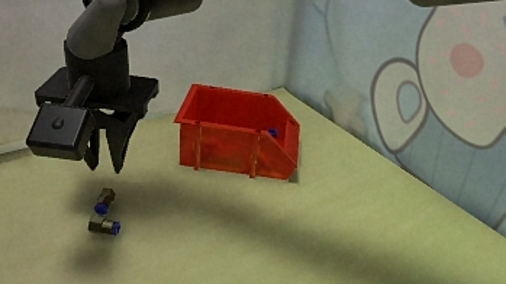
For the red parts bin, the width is 6 in.
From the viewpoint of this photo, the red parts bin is 28 in away.
